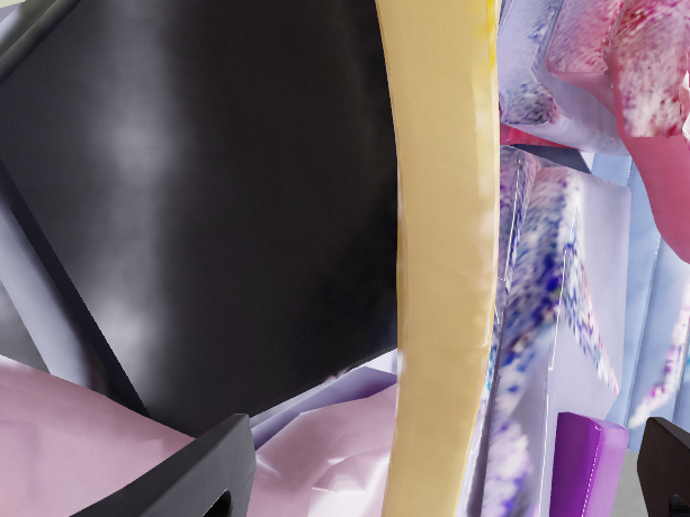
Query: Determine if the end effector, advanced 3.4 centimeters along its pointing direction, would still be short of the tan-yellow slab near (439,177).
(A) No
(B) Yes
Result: A
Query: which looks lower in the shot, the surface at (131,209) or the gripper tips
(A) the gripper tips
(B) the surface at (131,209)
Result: A
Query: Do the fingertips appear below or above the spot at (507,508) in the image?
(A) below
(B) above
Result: B
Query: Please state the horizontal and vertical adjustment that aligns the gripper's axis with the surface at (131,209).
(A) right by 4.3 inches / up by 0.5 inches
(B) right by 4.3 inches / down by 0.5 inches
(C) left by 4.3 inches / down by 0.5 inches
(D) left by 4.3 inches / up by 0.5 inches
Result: D
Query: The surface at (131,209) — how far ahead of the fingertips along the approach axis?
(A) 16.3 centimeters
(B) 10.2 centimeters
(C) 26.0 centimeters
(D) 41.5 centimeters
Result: B
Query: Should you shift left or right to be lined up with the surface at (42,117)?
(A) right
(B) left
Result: B
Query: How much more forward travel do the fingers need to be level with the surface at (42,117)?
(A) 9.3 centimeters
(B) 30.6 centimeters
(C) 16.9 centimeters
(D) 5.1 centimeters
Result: A
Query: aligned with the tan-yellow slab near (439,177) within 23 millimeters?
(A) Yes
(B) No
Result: B
